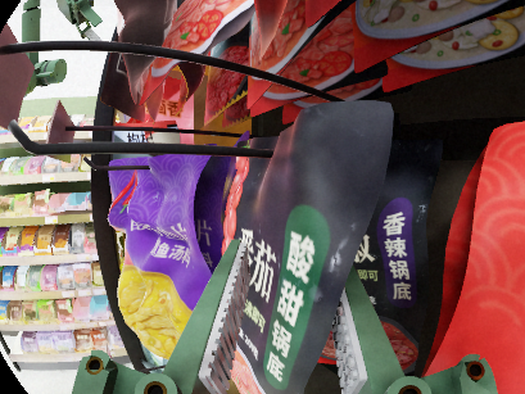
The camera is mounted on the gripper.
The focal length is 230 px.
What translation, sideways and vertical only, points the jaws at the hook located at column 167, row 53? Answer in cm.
5.6 cm to the left, then 10.2 cm up
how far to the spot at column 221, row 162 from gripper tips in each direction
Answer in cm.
6.0 cm to the left, then 2.6 cm up, then 10.8 cm forward
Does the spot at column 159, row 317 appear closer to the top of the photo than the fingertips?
no
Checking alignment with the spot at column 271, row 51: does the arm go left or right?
left
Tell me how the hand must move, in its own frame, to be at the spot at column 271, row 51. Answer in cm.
1.1 cm to the left, then 11.4 cm up, then 7.6 cm forward
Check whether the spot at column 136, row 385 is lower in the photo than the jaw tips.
yes
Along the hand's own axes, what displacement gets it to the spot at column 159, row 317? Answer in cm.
14.3 cm to the left, then 13.0 cm down, then 5.0 cm forward
